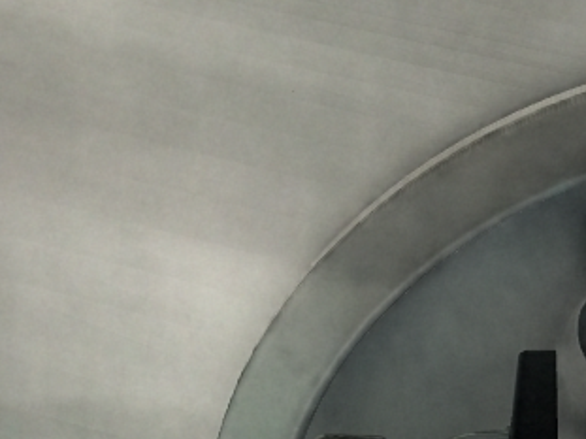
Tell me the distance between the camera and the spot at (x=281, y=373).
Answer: 4.9 in
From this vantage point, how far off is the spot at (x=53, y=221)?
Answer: 4.9 in
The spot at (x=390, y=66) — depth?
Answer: 4.2 in
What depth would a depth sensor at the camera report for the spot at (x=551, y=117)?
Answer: 4.0 in
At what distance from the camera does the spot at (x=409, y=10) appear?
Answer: 4.1 in
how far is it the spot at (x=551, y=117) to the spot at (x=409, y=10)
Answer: 0.8 in
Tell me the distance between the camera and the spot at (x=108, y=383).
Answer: 5.3 in
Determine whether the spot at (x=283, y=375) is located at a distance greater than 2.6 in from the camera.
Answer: yes
